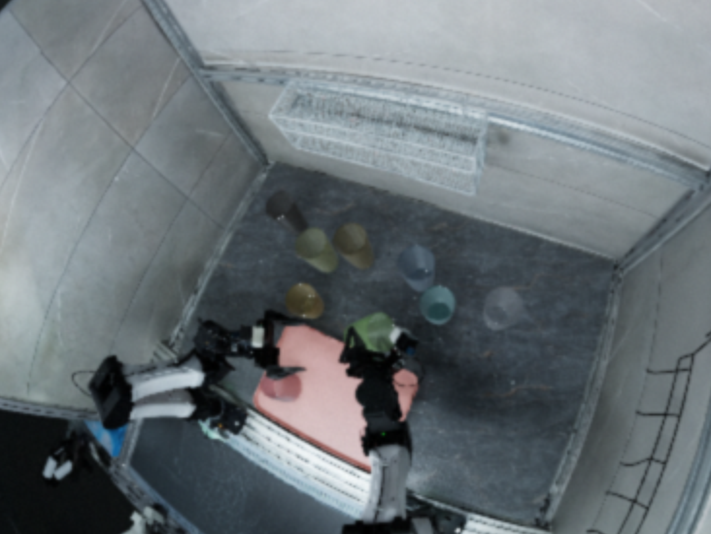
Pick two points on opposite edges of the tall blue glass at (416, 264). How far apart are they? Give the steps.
Real span: about 10.9 cm
Edge pixels: (416, 244), (416, 290)
Span in pixels = 290 - 244 = 46 px
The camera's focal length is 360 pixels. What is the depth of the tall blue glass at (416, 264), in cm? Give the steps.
Distance from the camera = focal length * real span / span in pixels = 360 * 10.9 / 46 = 85.3 cm
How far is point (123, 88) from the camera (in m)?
0.618
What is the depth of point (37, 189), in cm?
47.3
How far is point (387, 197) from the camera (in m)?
1.031
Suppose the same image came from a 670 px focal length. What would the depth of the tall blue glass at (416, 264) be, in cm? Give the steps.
Distance from the camera = focal length * real span / span in pixels = 670 * 10.9 / 46 = 158.8 cm
